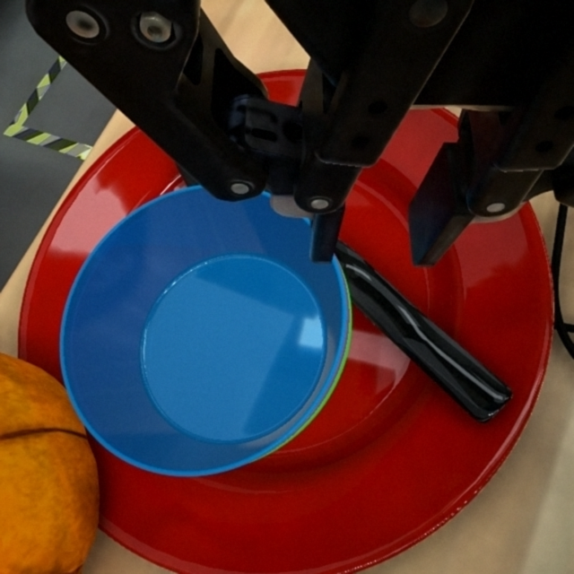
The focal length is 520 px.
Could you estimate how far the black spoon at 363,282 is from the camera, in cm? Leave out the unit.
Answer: 23.6
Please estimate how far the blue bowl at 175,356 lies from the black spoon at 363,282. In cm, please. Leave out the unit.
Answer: 9.7
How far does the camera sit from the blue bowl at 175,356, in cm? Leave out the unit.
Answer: 25.2
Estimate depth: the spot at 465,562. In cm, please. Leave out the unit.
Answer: 21.5
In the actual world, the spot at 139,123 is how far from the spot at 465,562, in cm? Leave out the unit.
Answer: 21.4
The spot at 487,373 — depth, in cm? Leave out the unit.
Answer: 21.4
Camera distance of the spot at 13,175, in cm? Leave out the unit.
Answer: 168.0
